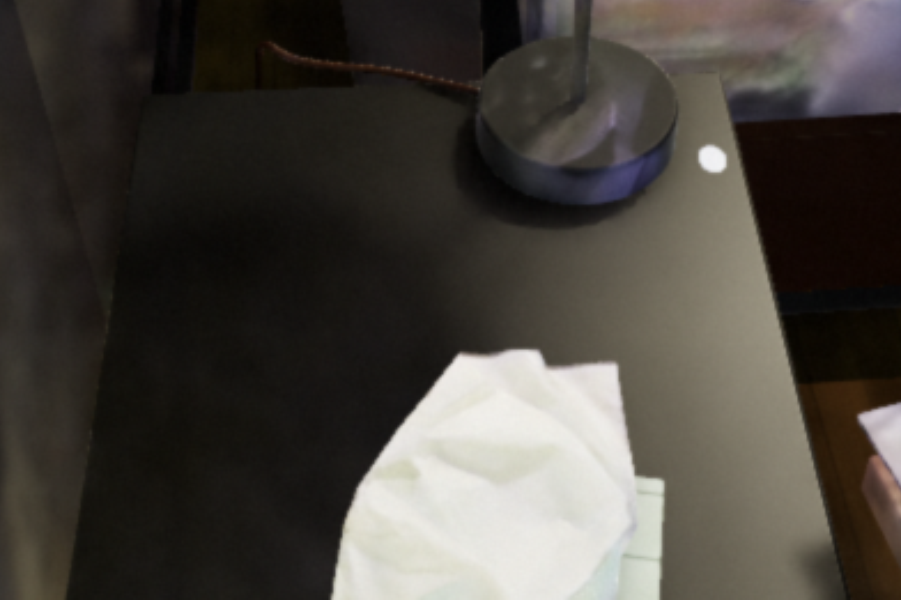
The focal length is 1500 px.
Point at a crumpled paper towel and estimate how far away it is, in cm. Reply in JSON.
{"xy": [513, 454], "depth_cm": 58.2}
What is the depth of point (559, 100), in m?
0.884
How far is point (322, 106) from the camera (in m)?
0.930
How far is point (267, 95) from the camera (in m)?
0.940
